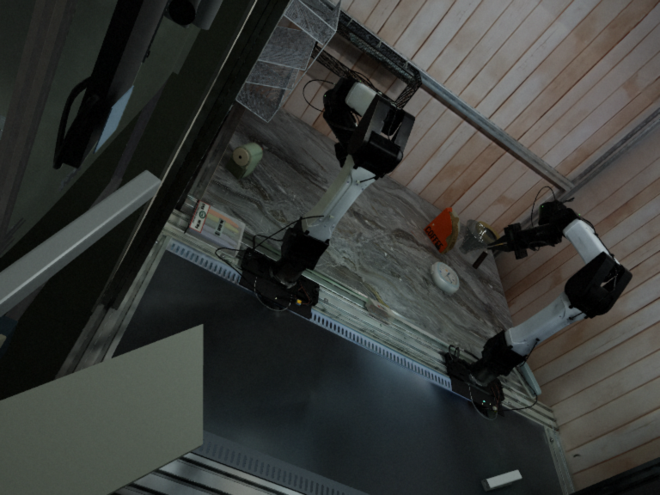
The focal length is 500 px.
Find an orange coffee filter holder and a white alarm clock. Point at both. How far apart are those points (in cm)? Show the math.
Orange coffee filter holder: at (439, 241), depth ≈ 171.0 cm
White alarm clock: at (439, 271), depth ≈ 155.9 cm
Offset across the image ≈ 9.8 cm
Depth offset = 171.0 - 155.9 = 15.1 cm
Straight-line distance = √(offset across the image² + depth offset²) = √(9.8² + 15.1²) = 18.0 cm
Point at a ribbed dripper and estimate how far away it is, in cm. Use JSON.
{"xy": [483, 237], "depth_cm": 155.4}
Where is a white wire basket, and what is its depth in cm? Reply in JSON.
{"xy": [333, 16], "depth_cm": 135.6}
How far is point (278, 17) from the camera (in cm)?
55.5
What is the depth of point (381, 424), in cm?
105.3
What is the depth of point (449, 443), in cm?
113.8
